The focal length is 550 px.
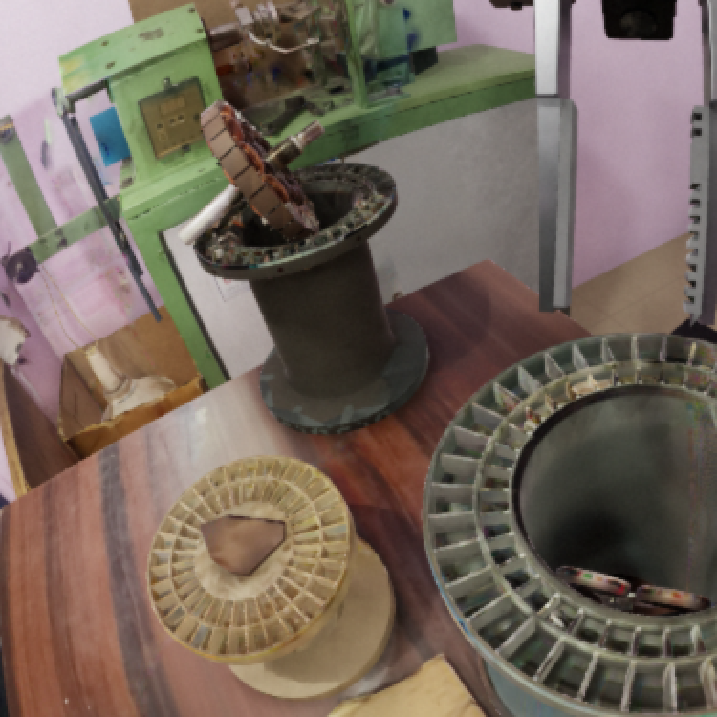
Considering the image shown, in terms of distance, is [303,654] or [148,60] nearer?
[303,654]

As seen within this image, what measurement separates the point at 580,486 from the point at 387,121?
29.22 inches

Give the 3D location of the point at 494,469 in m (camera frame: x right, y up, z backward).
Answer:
(0.046, -0.039, -0.184)

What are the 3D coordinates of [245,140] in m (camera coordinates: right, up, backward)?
(-0.080, 0.141, -0.342)

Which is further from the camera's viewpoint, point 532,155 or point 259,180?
point 532,155

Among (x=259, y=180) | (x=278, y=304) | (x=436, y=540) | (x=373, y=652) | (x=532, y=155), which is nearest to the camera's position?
(x=436, y=540)

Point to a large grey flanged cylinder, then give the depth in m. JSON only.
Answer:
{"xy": [564, 427], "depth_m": 0.197}

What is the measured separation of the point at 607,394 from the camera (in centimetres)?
19.3

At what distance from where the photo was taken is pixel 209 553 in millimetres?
282

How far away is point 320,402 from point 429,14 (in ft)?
2.431

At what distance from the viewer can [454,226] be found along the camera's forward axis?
3.249 feet

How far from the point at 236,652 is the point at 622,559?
0.728ft

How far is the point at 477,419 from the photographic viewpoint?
20.9 centimetres

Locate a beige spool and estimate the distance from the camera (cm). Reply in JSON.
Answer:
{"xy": [327, 612], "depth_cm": 24.8}

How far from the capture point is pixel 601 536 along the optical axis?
26.4 cm

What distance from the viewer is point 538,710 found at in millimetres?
237

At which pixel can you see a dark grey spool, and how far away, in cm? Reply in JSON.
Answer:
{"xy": [329, 375], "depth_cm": 44.5}

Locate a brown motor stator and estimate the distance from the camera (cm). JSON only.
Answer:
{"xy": [289, 215], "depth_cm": 34.6}

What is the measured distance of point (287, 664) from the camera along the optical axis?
0.981 feet

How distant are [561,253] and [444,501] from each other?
3.94 inches

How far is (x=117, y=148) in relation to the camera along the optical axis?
90.5cm
